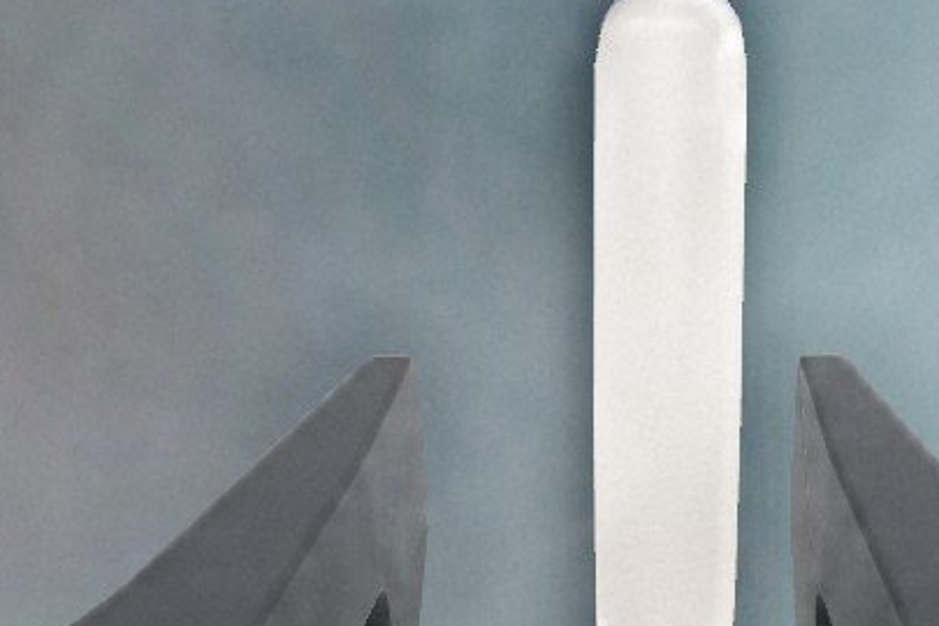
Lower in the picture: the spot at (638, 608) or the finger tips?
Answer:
the spot at (638, 608)
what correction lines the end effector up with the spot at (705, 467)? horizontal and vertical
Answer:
0.7 cm to the right, 1.2 cm down
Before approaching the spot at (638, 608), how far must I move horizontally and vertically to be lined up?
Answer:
0.2 cm to the right, 2.6 cm down
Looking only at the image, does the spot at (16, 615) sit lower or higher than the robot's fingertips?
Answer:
lower
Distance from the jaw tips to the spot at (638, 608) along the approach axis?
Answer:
0.8 cm
